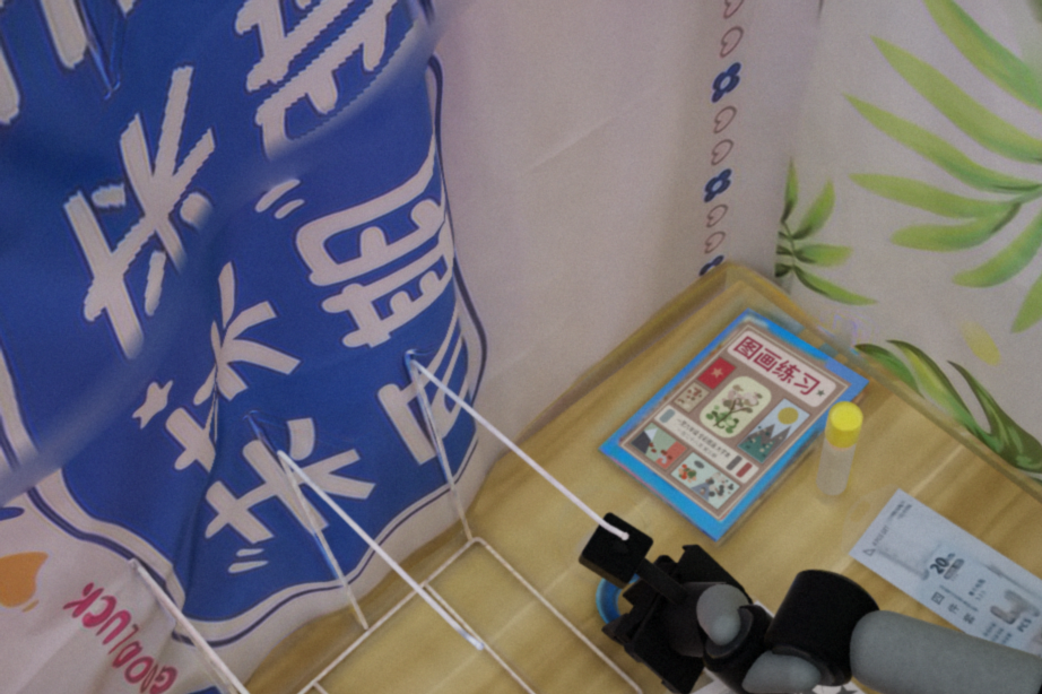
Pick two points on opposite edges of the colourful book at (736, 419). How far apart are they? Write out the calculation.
Physical size ≈ 13.8 cm
Edges: (683, 368), (787, 468)
Size in pixels = √((787 - 683)² + (468 - 368)²) = 144 px
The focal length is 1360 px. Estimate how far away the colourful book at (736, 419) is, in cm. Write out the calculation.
Depth = focal length · physical size / size in pixels = 1360 · 13.8 / 144 = 130.3 cm
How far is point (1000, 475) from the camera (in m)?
1.217
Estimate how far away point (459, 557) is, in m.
1.192
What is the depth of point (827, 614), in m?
0.900
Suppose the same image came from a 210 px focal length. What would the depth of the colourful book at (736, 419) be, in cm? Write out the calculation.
Depth = focal length · physical size / size in pixels = 210 · 13.8 / 144 = 20.1 cm
